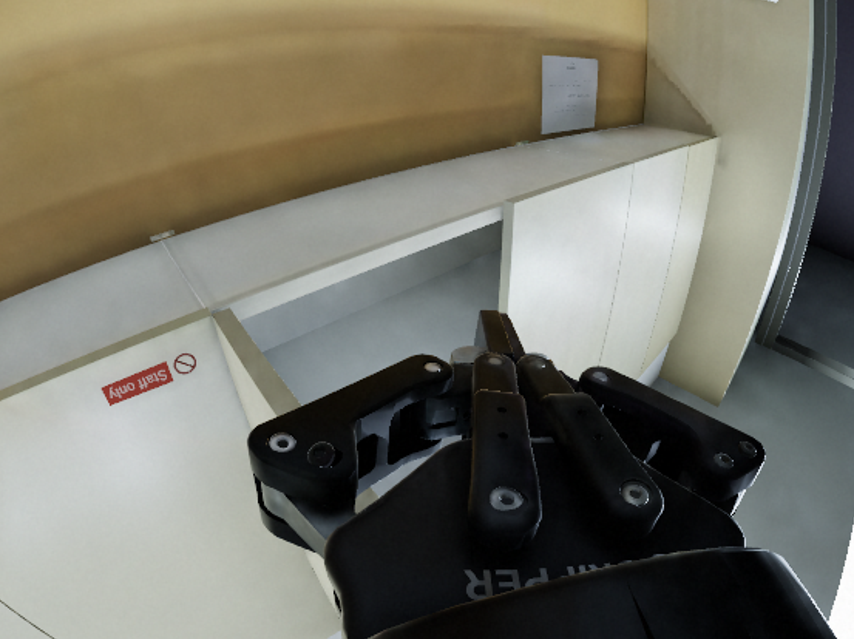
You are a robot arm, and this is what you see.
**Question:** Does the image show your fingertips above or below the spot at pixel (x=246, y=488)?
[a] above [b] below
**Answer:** [a] above

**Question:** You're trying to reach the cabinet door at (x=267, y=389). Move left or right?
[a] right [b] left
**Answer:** [b] left

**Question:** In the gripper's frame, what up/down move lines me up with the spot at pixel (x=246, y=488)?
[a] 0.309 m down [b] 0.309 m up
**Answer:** [a] 0.309 m down

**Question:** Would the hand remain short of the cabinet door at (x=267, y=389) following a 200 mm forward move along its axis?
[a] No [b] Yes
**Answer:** [a] No

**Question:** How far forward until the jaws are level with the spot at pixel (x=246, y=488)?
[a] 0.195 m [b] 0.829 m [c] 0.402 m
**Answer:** [a] 0.195 m

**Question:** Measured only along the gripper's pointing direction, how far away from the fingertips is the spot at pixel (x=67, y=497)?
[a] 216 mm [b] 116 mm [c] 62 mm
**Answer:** [c] 62 mm

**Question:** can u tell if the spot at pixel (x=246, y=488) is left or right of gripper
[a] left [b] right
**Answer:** [a] left

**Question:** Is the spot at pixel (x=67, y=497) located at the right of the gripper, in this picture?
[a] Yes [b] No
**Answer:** [b] No

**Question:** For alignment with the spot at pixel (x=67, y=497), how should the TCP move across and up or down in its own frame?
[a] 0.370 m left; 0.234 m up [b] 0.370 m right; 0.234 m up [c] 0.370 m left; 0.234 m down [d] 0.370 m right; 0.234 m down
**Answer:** [c] 0.370 m left; 0.234 m down

